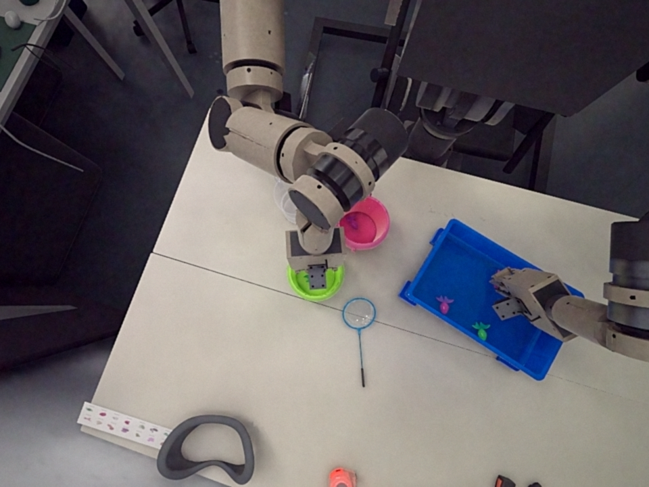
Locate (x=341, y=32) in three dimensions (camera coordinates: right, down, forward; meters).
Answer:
(0.083, -1.114, 1.625)

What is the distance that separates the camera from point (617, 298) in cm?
28.7

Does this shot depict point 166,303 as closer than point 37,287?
Yes

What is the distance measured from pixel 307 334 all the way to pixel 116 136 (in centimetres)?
160.8

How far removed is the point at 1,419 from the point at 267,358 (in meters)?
0.566

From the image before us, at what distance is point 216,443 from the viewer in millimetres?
637

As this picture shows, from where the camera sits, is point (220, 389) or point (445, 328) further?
point (445, 328)

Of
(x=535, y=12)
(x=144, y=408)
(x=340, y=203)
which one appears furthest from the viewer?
(x=144, y=408)

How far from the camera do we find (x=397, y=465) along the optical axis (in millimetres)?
643

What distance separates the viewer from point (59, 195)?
1285 mm

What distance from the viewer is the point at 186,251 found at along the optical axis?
713mm

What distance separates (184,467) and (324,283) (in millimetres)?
499

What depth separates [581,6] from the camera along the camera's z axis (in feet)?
1.177

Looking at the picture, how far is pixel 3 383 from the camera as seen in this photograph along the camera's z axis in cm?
72.1

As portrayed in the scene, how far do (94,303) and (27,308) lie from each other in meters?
0.357

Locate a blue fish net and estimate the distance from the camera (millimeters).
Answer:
(356, 313), 694 millimeters

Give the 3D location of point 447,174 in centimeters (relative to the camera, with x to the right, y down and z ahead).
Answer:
(29.9, -16.8, 77.1)

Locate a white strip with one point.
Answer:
[103, 421]

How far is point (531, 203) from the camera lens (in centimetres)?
76.4
